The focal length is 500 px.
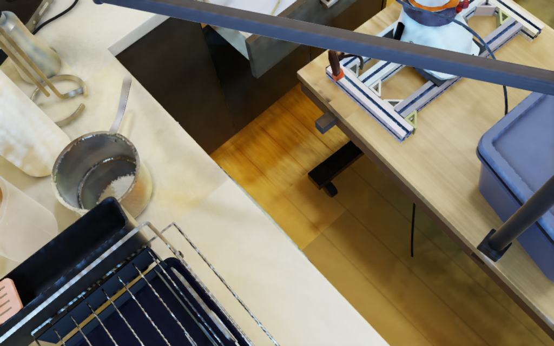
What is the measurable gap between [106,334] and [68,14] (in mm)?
820

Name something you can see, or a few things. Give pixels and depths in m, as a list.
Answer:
- metal pot (87, 157): 1.035 m
- paper towel holder (45, 80): 1.079 m

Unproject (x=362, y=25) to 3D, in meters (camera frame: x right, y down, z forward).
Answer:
(0.235, -0.407, 1.385)

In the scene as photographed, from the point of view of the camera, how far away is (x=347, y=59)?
1311 mm

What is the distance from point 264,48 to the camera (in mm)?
1288

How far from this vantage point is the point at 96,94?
115.4 centimetres

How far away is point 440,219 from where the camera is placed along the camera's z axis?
1176mm

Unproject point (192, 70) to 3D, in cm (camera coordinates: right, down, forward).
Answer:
(-25.7, -31.1, 152.4)

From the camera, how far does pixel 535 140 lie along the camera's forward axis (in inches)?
38.99

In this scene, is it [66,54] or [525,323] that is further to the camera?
[525,323]

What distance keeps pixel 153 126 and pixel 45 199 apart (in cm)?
27.1

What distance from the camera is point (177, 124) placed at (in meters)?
1.101

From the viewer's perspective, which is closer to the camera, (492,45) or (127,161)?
(127,161)

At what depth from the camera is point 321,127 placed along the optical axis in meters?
1.308

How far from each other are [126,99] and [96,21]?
356mm

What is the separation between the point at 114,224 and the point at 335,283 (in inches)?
43.81

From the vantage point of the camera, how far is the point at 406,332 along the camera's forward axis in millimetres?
1744

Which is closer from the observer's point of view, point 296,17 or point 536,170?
point 536,170
